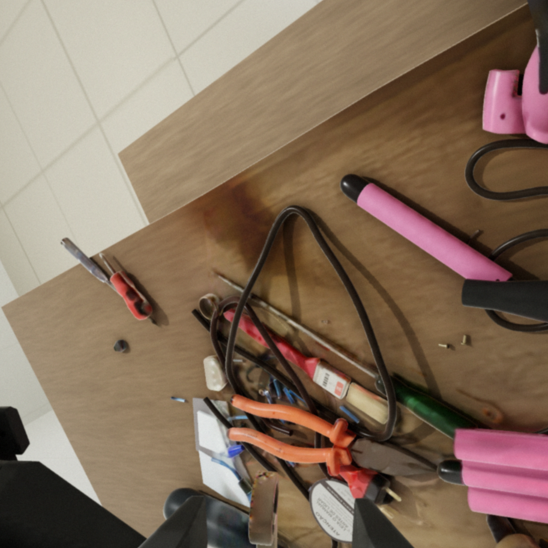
Camera distance of the green handled screwdriver at pixel (427, 406)? Reply in plain English.
Answer: Depth: 421 millimeters.
Estimate the true distance between the black power cord at pixel (376, 353) and the spot at pixel (538, 90). Reply in plain English.
Answer: 219 millimeters
How much farther into the scene does the paintbrush at pixel (316, 370) lie than the spot at pixel (455, 429)? Reply in plain English.
Answer: The gap is 82 millimeters.
I'd like to know which is nearer the camera: the black power cord at pixel (376, 353) or the orange pliers at pixel (340, 457). Reply in plain English.
Answer: The closer one is the black power cord.
Which of these is closer to the viewer: the spot at pixel (541, 11) or the spot at pixel (485, 5)? Reply in plain English.
Answer: It's the spot at pixel (541, 11).
In this picture, how far from the camera is the spot at pixel (243, 242)? Reply in plain English.
Answer: The depth is 504 millimeters.
Is the spot at pixel (395, 504) in front of the spot at pixel (538, 90), as seen from the camera? (Y/N)
Answer: N
